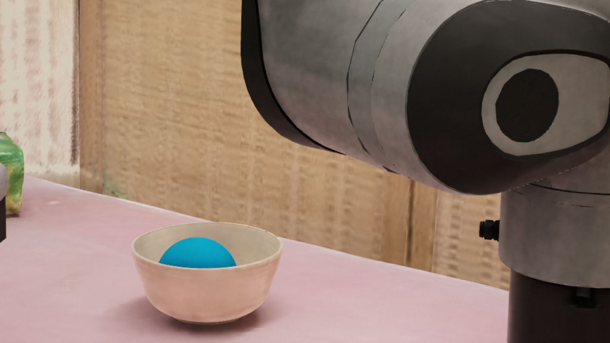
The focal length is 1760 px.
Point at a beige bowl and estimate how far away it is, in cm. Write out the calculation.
Position in the image: (174, 287)
Endpoints: (138, 273), (275, 273)
Apparent span = 275 - 138 = 137 px
Real span ≈ 10.2 cm
Distance from the camera = focal length * real span / apparent span = 1760 * 10.2 / 137 = 131.0 cm
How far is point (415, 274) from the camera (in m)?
1.46
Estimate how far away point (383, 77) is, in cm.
76.3
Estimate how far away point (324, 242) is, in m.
1.88
